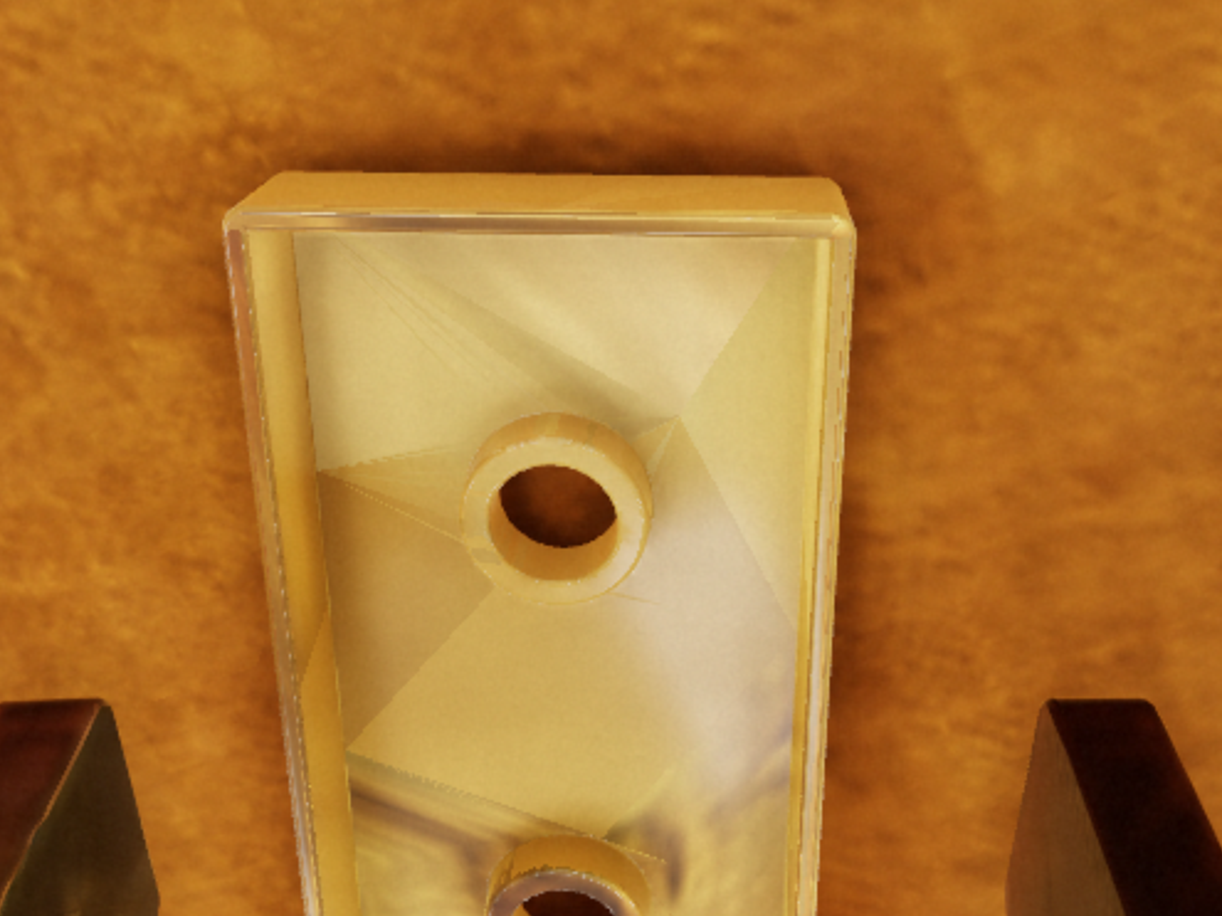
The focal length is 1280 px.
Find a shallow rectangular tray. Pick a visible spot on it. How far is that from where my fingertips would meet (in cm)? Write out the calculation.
Where the fingertips would meet: pixel (570, 748), depth ≈ 9.4 cm
Shallow rectangular tray: pixel (628, 650), depth ≈ 10.0 cm
Forward = object depth − fingertip depth = 10.0 − 9.4 = 0.6 cm
Right of the fingertips ≈ 0.4 cm
Down from the fingertips ≈ -0.6 cm
Straight-line distance = √(forward² + right² + down²) = √(0.6² + 0.4² + (-0.6)²) = 0.9 cm
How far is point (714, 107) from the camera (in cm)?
8.7
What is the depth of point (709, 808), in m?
0.10
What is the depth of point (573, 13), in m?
0.09
